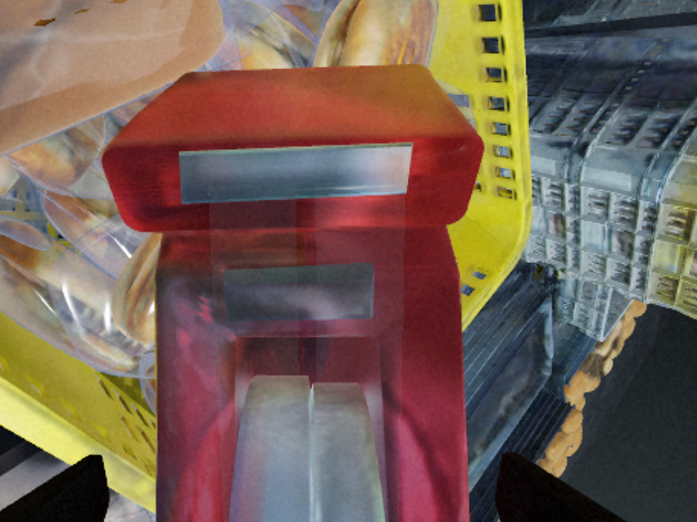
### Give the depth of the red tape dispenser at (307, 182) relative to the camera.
0.062 m

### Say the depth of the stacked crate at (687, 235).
0.973 m

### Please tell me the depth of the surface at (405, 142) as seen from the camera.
0.064 m

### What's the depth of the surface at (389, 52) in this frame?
0.298 m

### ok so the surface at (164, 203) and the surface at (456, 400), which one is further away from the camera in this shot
the surface at (456, 400)

